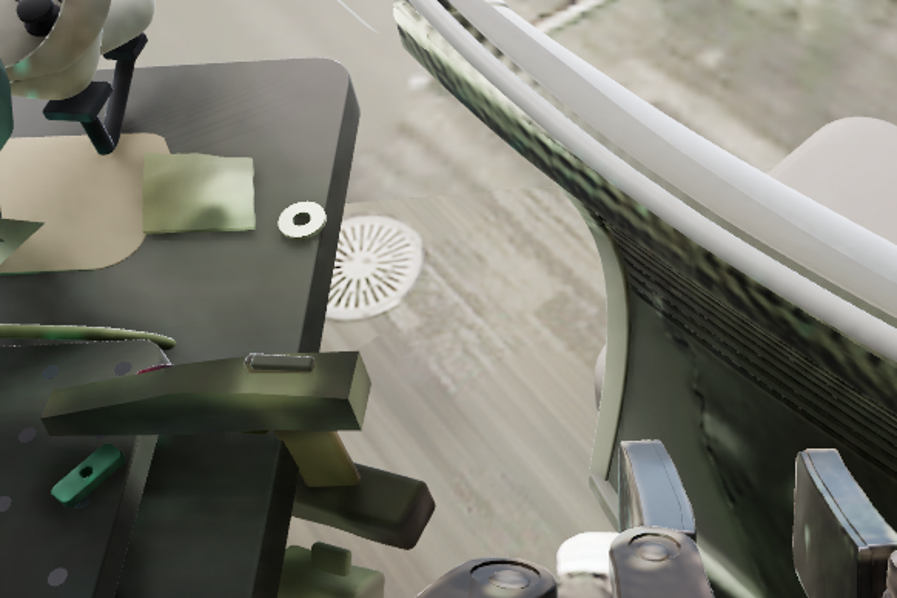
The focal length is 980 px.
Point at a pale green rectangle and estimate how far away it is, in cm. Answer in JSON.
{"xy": [179, 190], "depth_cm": 41.8}
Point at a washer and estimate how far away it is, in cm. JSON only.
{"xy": [293, 231], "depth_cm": 39.9}
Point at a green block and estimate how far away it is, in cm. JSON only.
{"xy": [74, 487], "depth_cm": 31.5}
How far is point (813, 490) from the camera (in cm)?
15.0
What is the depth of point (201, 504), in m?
0.328
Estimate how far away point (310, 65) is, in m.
0.469
